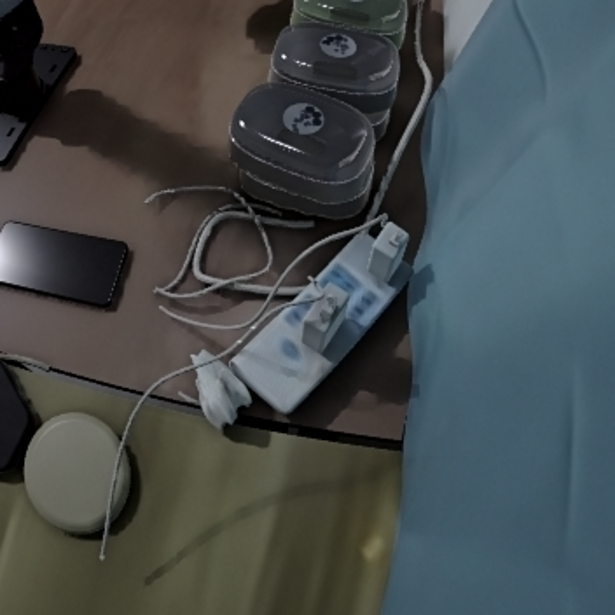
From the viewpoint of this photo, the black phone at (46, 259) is 504 mm away.
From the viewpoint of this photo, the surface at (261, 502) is 448 mm away.
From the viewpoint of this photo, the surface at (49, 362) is 475 mm away.
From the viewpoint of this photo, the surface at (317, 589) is 422 mm away.
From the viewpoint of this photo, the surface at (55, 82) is 592 mm away.
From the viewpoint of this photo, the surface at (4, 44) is 472 mm away.
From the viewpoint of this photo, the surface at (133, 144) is 574 mm away.
